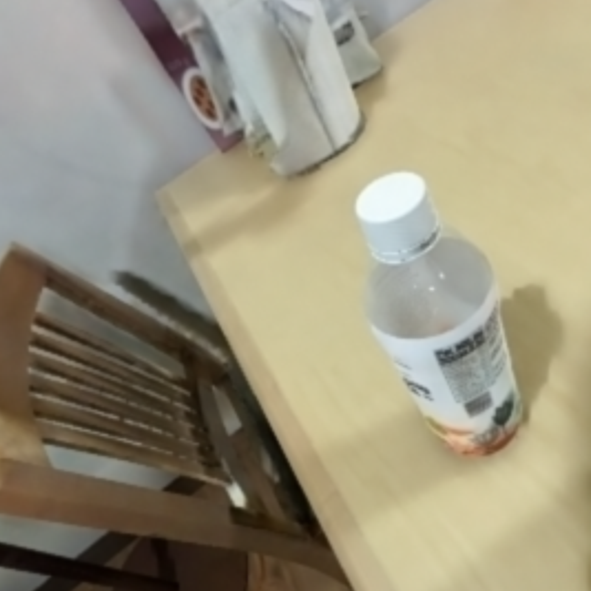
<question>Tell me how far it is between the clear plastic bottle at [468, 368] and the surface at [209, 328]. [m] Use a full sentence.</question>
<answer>The 3D distance between the clear plastic bottle at [468, 368] and the surface at [209, 328] comes to 0.917 m.</answer>
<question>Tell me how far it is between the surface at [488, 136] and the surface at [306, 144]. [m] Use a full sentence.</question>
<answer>The 3D distance between the surface at [488, 136] and the surface at [306, 144] comes to 0.245 m.</answer>
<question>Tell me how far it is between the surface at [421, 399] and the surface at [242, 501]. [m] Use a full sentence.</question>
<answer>The 3D distance between the surface at [421, 399] and the surface at [242, 501] comes to 0.484 m.</answer>
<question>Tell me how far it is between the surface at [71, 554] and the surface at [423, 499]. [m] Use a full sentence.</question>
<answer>The 3D distance between the surface at [71, 554] and the surface at [423, 499] comes to 1.337 m.</answer>
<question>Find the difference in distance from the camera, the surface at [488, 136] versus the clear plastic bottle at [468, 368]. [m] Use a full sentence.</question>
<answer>The difference in camera distance, the surface at [488, 136] minus the clear plastic bottle at [468, 368], is 0.305 m.</answer>
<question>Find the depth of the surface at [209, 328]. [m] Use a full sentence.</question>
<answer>In this image, the depth of the surface at [209, 328] is roughly 1.079 m.</answer>
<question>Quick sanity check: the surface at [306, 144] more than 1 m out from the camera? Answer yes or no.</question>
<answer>No.</answer>
